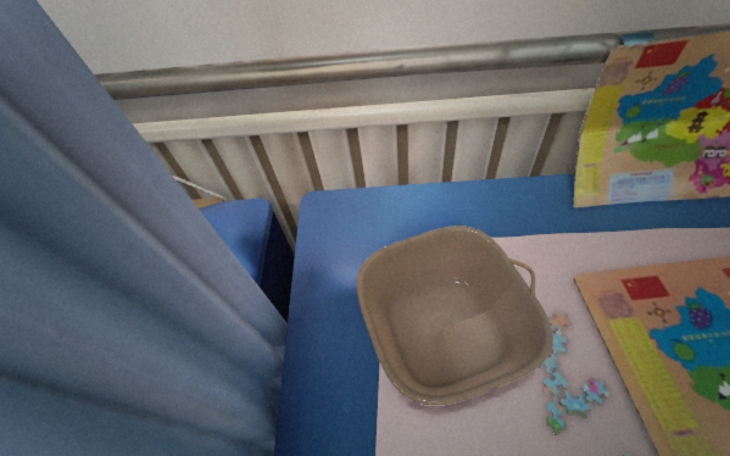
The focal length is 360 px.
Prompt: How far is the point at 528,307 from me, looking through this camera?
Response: 441 mm

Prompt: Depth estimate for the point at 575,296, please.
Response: 518 mm

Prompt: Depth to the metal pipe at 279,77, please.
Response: 516 mm

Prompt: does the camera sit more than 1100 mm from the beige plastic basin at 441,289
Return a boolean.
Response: False

